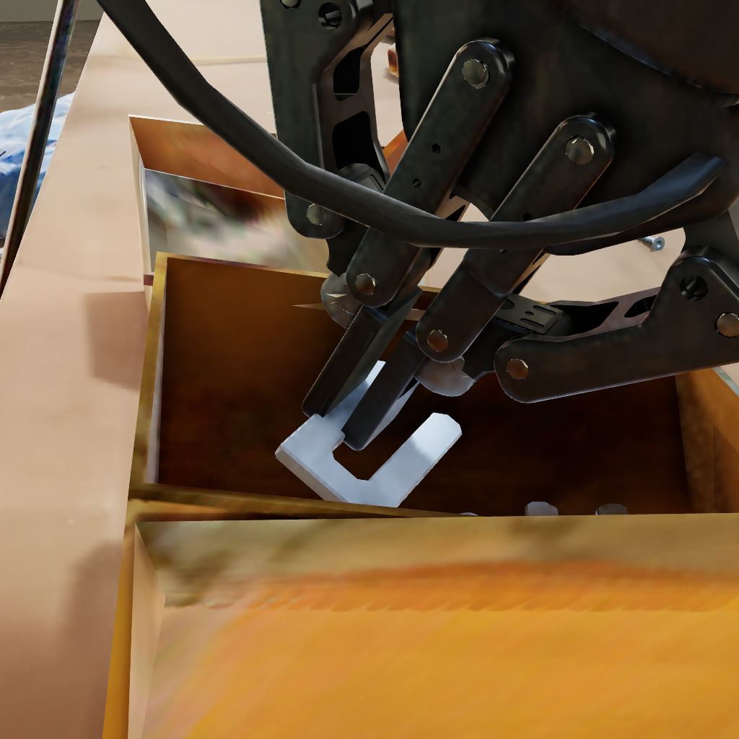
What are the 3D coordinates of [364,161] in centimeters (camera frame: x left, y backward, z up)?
(0.1, -30.3, 4.9)

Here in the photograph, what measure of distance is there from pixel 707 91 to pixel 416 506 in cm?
18.0

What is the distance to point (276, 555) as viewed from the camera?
246 mm

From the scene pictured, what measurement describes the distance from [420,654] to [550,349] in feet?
0.230

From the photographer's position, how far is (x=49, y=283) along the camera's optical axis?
56.5cm

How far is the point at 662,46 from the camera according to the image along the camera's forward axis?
0.218 meters

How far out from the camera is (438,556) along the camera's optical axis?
0.245 meters

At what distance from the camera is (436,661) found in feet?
0.842

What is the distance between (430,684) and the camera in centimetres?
26.1

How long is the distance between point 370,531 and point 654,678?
67mm

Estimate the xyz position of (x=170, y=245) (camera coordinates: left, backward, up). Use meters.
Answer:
(0.072, -0.465, 0.045)

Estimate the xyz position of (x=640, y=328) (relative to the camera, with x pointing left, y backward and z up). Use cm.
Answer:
(-5.6, -26.4, 0.8)

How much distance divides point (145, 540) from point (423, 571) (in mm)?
54

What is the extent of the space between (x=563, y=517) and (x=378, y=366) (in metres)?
0.097

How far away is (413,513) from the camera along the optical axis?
0.254 metres

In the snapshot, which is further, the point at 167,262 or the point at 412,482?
the point at 167,262

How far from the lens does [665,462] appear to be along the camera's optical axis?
14.87 inches

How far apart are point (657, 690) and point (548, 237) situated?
10.2 cm

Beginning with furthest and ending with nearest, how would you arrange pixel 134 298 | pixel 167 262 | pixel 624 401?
pixel 134 298, pixel 624 401, pixel 167 262

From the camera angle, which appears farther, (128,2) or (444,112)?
(444,112)

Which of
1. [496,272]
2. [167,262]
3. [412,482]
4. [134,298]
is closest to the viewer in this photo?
[496,272]

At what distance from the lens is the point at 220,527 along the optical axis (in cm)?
24.9
